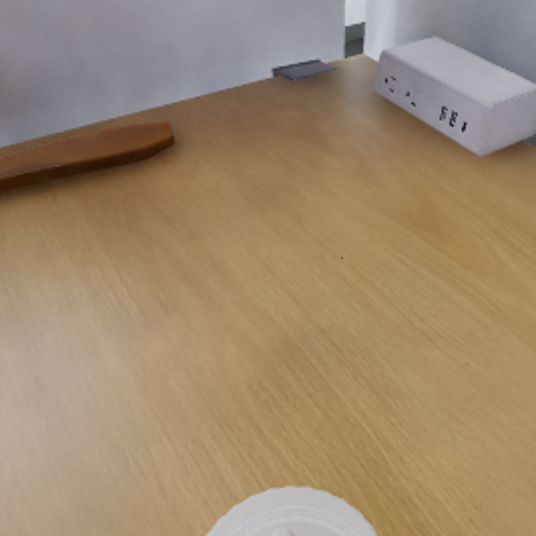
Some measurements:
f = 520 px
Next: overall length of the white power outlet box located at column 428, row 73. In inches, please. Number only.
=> 7.7
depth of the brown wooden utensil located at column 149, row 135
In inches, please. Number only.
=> 20.7
